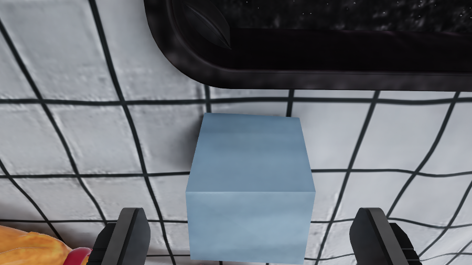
- Looking at the picture, what's the actual width of the light blue cube? Tell me briefly.
- It's about 2 inches across.
- Give me a length estimate for the light blue cube. Tell me briefly.
- Best guess, 3 inches.
- Tell me the distance from the viewpoint to the light blue cube. Tell me briefly.
- The camera is 4 inches from the light blue cube.
